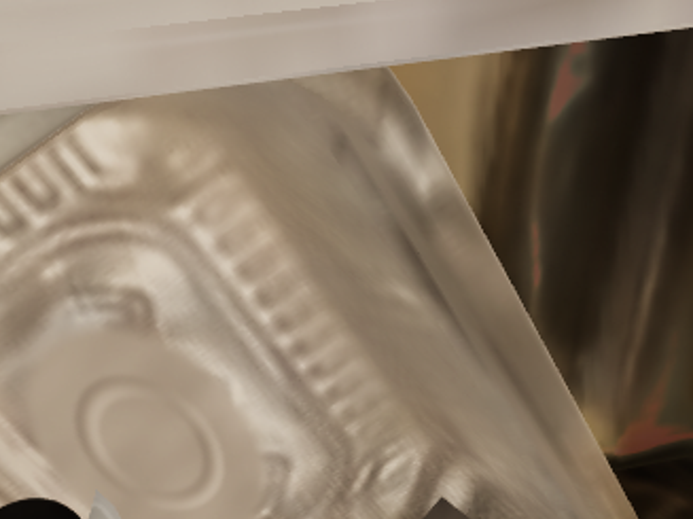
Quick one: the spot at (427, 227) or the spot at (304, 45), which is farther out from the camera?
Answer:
the spot at (427, 227)
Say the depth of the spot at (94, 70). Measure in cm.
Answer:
Maybe 5.8 cm.
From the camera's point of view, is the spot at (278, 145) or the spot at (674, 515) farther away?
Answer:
The spot at (674, 515) is more distant.
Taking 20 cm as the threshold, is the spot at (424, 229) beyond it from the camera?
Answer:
No.
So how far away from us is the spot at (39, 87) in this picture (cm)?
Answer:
About 5.7 cm from the camera.
